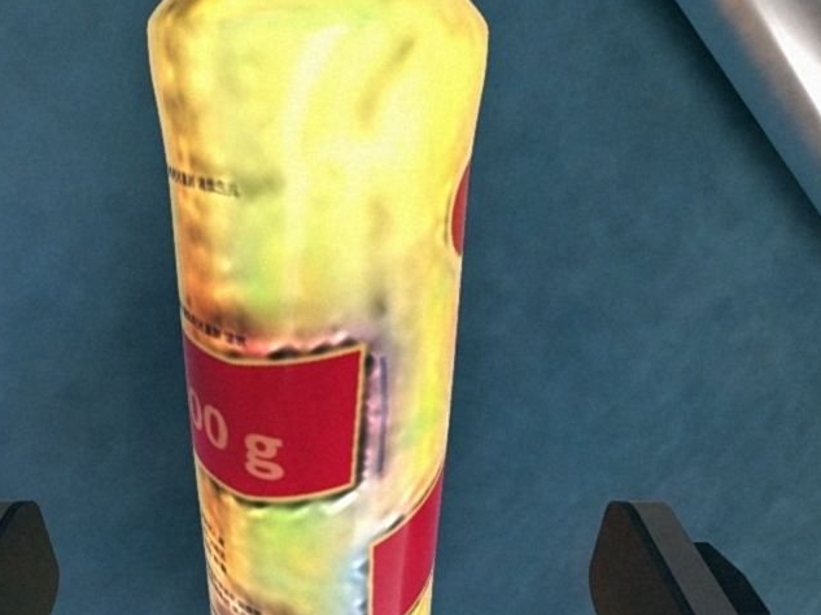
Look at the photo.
Would you say the end effector should go up or down, in its camera view, to point directly at the yellow bottle near x=385, y=51? Return JSON.
Answer:
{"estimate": "up"}
Would you say the end effector should go up or down, in its camera view, to point directly at the spot at x=101, y=118? Return JSON.
Answer:
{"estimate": "up"}
Can you tell how far the yellow bottle near x=385, y=51 is from the camera? [metres] Return JSON.
Answer:
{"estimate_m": 0.084}
The spot at x=101, y=118 is to the right of the end effector, true? Return JSON.
Answer:
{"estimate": false}
Q: lateral offset of the yellow bottle near x=385, y=51 from the end effector's fingertips. [metres] Return JSON. Use signs: + is left.
Answer:
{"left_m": -0.009}
